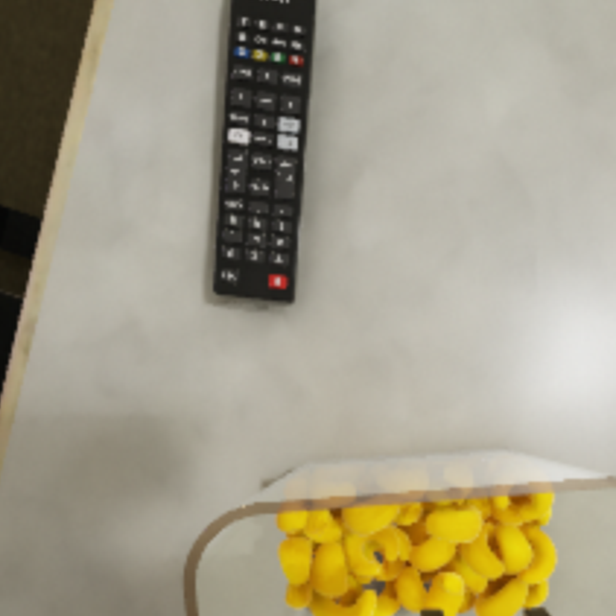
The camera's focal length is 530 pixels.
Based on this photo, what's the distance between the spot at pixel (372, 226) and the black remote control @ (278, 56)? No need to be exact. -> roughly 9 cm
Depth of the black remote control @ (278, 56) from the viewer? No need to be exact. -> roughly 32 cm
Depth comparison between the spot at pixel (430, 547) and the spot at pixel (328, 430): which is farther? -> the spot at pixel (328, 430)
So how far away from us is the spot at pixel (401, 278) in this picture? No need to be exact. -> roughly 31 cm
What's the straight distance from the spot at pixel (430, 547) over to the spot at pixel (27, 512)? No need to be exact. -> roughly 23 cm
